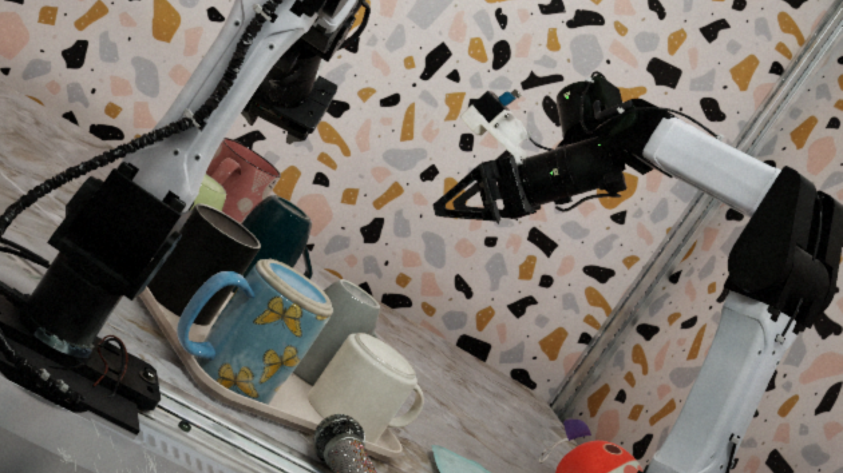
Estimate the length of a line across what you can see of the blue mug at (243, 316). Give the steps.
Physical size ≈ 11.8 cm
Edge pixels: (200, 287), (302, 357)
Size in pixels = √((302 - 200)² + (357 - 287)²) = 124 px
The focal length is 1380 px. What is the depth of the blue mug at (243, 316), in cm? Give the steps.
Depth = focal length × physical size / size in pixels = 1380 × 11.8 / 124 = 131.3 cm
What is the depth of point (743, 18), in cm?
204.0
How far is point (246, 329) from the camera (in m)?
1.253
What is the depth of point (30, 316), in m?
1.097
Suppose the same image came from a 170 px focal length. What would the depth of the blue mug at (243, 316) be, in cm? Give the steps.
Depth = focal length × physical size / size in pixels = 170 × 11.8 / 124 = 16.2 cm
